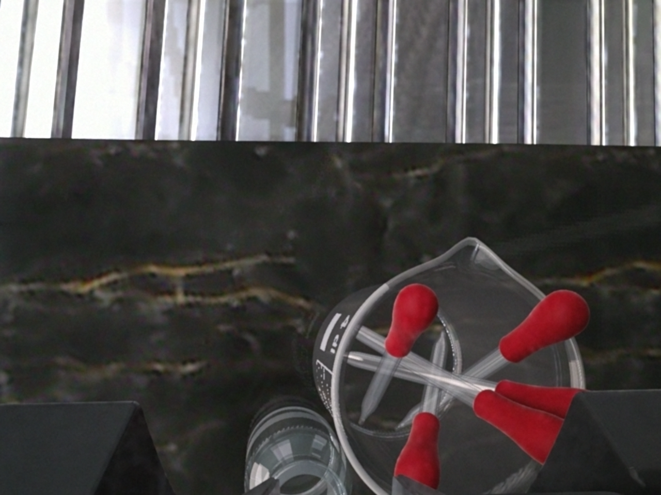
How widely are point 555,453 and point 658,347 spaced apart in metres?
0.303

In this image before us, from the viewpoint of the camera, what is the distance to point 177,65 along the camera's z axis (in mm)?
300

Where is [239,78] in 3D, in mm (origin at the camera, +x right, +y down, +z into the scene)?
(-47, -88, 304)

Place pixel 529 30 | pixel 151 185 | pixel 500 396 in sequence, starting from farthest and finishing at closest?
pixel 529 30 > pixel 151 185 > pixel 500 396

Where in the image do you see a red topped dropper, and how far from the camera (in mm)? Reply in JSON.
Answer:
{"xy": [538, 427], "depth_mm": 169}

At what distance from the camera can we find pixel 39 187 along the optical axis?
0.285 meters

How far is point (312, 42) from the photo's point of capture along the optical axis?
12.70 inches

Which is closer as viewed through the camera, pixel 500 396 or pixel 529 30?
pixel 500 396

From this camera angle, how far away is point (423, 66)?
316mm

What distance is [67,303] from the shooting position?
28.1cm

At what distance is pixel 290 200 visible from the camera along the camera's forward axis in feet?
0.982

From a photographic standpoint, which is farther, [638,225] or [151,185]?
[638,225]

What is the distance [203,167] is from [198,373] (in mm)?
102

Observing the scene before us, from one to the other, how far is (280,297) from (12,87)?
16.8 cm

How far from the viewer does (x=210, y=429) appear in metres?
0.283

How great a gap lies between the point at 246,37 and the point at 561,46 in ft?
0.570

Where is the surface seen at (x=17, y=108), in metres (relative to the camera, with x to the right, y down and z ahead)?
(-0.154, -0.069, 0.289)

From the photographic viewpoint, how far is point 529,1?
0.339 m
